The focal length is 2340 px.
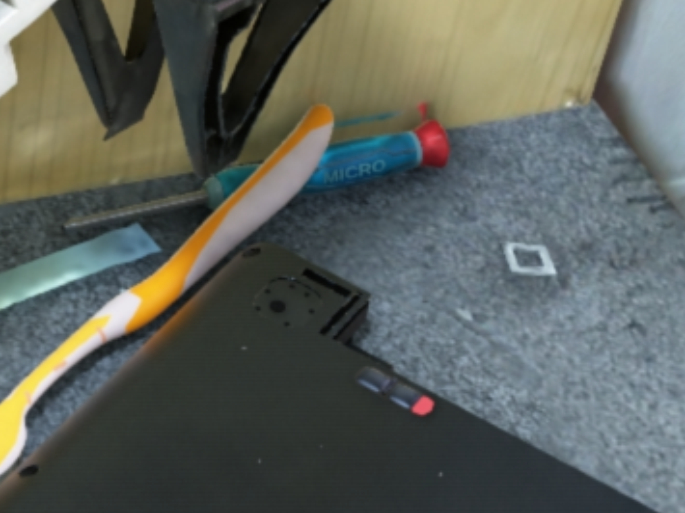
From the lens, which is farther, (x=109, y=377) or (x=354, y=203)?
(x=354, y=203)

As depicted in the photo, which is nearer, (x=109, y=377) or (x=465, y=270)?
(x=109, y=377)

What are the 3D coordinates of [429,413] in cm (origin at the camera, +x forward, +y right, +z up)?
(65.3, 2.4, -4.4)

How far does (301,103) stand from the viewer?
2.443 ft

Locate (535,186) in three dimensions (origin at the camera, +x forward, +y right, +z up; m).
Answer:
(0.767, 0.063, 0.023)

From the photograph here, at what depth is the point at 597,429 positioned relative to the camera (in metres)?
0.688

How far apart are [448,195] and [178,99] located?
0.198 m

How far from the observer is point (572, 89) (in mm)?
795

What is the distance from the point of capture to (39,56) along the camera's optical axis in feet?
2.249

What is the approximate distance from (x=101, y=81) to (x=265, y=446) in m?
0.111

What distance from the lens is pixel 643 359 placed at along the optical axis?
713 mm

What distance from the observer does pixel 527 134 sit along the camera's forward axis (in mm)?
787

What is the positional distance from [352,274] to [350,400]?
77mm

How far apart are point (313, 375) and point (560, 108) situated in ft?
0.604

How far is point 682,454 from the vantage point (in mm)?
686

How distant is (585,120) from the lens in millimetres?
797

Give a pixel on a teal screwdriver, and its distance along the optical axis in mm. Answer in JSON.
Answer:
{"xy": [375, 162], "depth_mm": 748}

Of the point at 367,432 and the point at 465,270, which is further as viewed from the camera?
the point at 465,270
